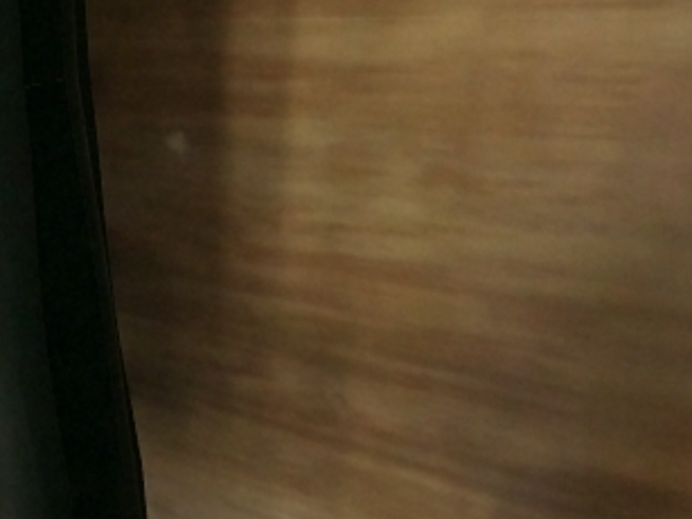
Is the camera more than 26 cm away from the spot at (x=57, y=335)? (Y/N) N
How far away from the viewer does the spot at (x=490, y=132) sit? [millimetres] 149 mm or so.
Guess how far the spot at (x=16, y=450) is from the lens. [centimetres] Roughly 16.2 cm.
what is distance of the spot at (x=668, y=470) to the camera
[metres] The spot at (x=668, y=470) sits about 0.141 m away.
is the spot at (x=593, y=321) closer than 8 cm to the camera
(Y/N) N
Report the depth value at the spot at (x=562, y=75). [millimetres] About 141 mm.
